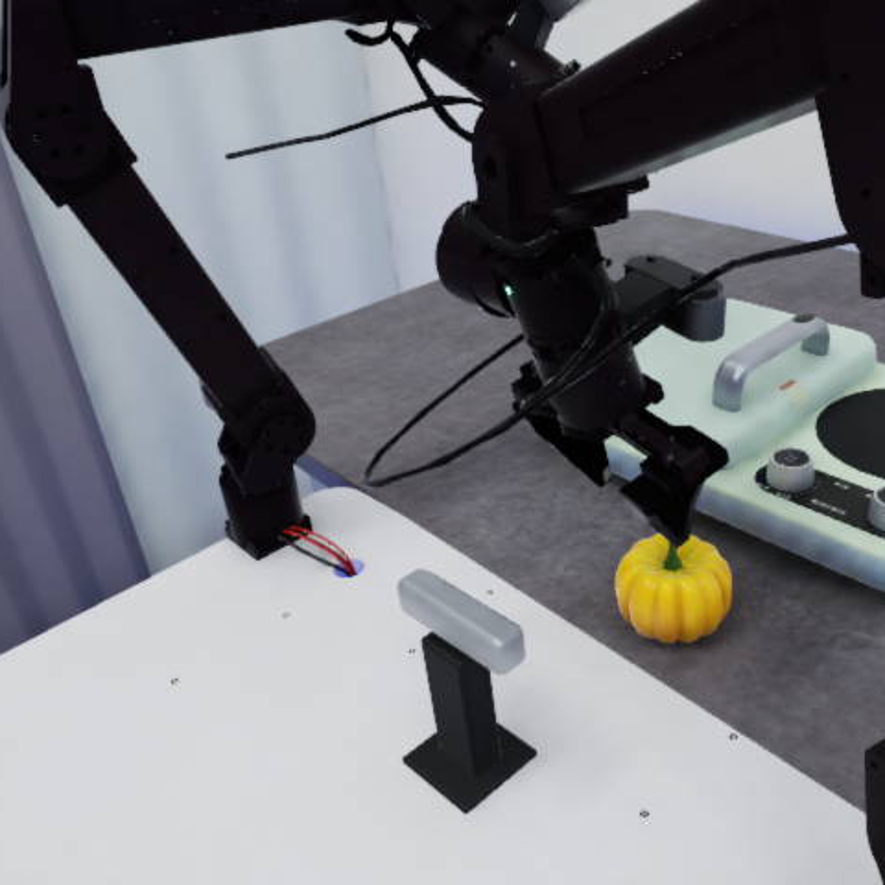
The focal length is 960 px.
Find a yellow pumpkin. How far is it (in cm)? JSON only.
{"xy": [662, 596], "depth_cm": 64.0}
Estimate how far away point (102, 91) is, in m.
1.63
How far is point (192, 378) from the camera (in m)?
1.92
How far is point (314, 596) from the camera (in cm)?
74.8
